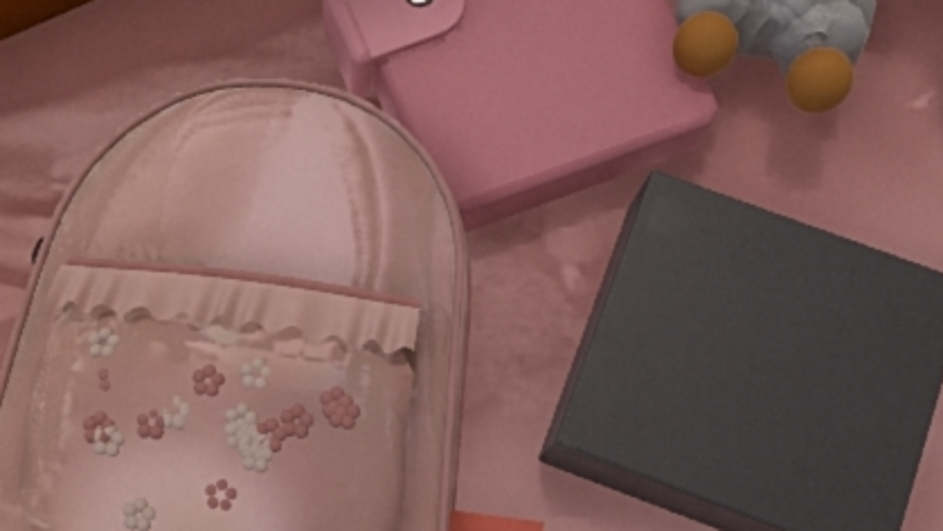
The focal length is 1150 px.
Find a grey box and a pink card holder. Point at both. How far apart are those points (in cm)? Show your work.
Grey box: pixel (730, 370), depth ≈ 23.7 cm
Pink card holder: pixel (489, 10), depth ≈ 26.1 cm
Gap across the image ≈ 9.5 cm
Depth gap = 26.1 - 23.7 = 2.4 cm
Distance = sqrt(gap across the image^2 + depth gap^2) = sqrt(9.5^2 + 2.4^2) = 9.8 cm
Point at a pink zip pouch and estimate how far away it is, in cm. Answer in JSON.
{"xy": [275, 291], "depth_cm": 20.9}
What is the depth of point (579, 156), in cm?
25.3
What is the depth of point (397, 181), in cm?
22.3
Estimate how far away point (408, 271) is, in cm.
21.8
